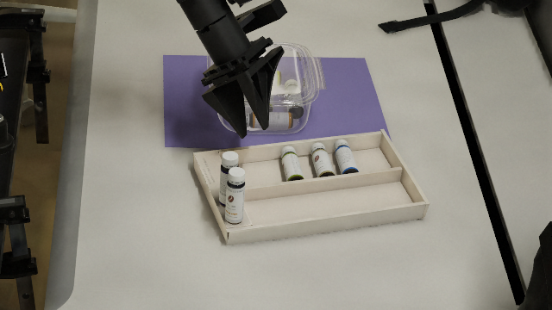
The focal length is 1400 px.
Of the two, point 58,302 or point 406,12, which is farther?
point 406,12

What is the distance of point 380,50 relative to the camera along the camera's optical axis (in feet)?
7.43

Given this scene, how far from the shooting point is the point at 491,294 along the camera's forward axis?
1780 millimetres

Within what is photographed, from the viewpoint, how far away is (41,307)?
2777mm

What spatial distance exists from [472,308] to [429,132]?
0.40 m

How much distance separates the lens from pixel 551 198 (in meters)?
1.96

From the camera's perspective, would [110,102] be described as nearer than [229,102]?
No

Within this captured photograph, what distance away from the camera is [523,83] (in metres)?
2.21

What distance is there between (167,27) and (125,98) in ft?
0.75

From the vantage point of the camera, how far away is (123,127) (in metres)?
2.04

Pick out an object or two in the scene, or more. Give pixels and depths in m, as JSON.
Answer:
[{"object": "white bottle", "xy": [291, 160], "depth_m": 1.947}, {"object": "black backpack", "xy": [441, 17], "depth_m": 2.362}]

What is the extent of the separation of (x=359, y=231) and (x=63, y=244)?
0.39 metres

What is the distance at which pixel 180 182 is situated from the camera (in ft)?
6.34

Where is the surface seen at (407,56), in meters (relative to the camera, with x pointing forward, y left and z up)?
(2.256, -0.212, 0.159)

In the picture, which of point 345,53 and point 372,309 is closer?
point 372,309

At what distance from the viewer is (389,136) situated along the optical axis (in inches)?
80.99

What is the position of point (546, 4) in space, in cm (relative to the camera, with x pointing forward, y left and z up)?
(229.6, -44.3, 24.7)

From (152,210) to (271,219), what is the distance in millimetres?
160
